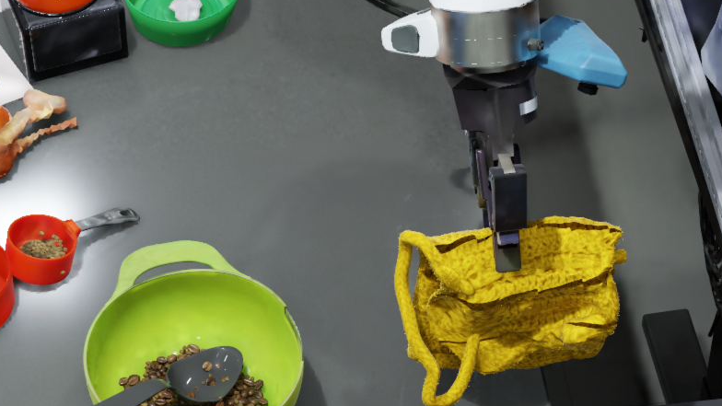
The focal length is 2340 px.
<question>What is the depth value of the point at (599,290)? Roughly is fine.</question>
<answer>approximately 1.9 m</answer>
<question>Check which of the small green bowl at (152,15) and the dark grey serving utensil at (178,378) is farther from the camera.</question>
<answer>the small green bowl</answer>
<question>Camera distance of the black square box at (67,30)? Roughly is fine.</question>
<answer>approximately 2.3 m</answer>
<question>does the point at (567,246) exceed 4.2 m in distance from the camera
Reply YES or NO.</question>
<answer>NO</answer>
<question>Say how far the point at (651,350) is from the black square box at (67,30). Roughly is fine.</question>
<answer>approximately 1.2 m</answer>
